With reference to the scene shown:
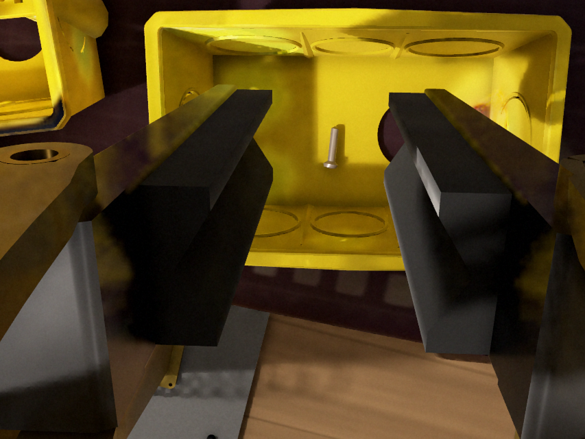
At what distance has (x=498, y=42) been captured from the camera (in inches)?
6.22

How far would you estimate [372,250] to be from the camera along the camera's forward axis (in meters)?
0.160

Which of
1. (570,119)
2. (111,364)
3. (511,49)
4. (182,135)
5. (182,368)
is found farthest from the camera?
(182,368)

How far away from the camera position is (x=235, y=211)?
96 millimetres

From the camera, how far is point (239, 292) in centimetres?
21.0

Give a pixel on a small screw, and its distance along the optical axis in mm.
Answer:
(334, 138), 190 mm

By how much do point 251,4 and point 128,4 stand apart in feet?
0.129

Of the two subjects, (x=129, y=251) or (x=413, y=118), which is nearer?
(x=129, y=251)

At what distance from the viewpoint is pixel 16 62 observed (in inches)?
7.72

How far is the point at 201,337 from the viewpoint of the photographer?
0.071m

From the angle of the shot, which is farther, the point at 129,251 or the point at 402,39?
the point at 402,39

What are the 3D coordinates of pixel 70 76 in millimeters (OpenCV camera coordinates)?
(-61, -39, 166)

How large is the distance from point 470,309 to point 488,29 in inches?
3.84

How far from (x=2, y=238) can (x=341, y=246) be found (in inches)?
5.13

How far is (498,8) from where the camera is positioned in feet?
0.602

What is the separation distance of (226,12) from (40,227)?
117 millimetres

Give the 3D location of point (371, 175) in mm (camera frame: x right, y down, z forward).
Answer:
(26, -15, 195)

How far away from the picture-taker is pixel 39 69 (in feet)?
0.643
